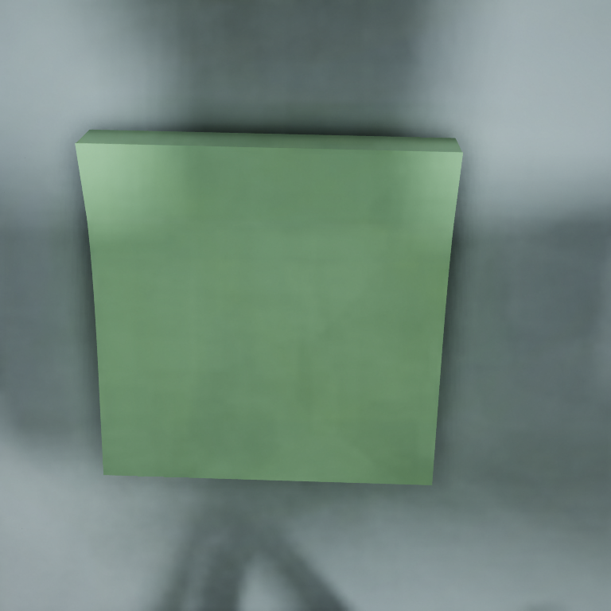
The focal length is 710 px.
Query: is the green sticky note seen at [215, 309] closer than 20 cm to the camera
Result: Yes
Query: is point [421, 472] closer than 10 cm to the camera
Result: No
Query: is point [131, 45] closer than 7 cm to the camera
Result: No
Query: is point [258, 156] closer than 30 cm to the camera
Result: Yes
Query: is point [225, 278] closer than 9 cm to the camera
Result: No
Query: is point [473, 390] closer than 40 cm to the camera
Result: Yes
